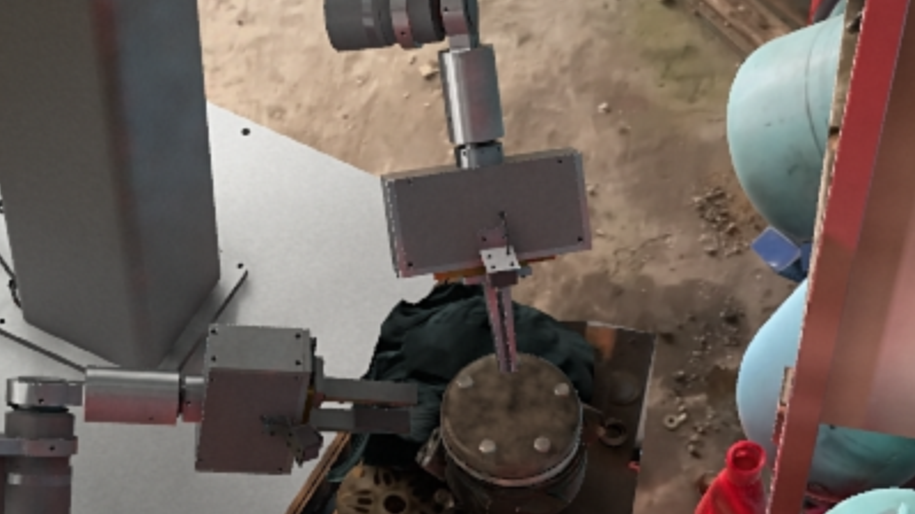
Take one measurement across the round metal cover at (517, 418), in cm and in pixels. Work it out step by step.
True size ~ 12.1 cm
Edge pixels: (440, 418), (582, 418)
Size in the image = 582 - 440 = 142 px
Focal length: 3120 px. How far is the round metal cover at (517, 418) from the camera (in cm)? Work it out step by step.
Depth = focal length * true size / size in the image = 3120 * 12.1 / 142 = 265.9 cm
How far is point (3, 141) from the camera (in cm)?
280.5
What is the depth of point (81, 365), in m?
3.042
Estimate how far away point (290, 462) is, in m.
2.673
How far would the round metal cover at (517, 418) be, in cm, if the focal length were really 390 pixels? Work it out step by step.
Depth = focal length * true size / size in the image = 390 * 12.1 / 142 = 33.2 cm
